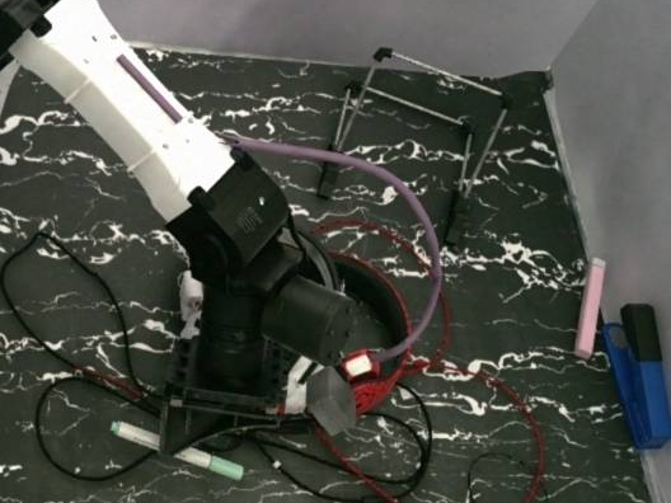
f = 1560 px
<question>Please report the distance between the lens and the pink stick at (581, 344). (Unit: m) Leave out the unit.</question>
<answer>1.70</answer>
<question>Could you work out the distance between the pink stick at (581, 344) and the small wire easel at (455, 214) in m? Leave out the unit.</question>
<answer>0.20</answer>
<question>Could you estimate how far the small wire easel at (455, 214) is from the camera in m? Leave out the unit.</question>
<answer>1.73</answer>
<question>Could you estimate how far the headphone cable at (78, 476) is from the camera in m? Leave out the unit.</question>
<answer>1.44</answer>
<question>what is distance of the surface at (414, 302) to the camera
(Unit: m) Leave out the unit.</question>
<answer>1.67</answer>
